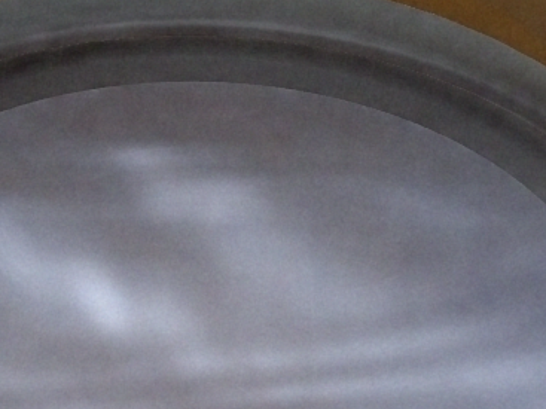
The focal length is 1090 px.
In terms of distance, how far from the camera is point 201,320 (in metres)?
0.060

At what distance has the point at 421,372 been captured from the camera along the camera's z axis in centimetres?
6.4

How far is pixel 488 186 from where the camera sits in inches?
2.17

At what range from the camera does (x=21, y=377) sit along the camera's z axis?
6.2 centimetres

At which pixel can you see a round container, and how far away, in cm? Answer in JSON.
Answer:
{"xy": [444, 321], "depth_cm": 6.1}

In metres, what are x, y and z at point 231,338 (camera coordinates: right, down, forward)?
(-0.002, 0.008, 0.061)

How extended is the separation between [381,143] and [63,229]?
0.017 m

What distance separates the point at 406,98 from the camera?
52 mm

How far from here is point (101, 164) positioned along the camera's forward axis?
54 mm

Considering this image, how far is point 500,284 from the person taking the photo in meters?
0.059

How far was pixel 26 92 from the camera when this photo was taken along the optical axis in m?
0.051

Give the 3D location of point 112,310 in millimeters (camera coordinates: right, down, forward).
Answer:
(-9, 6, 59)
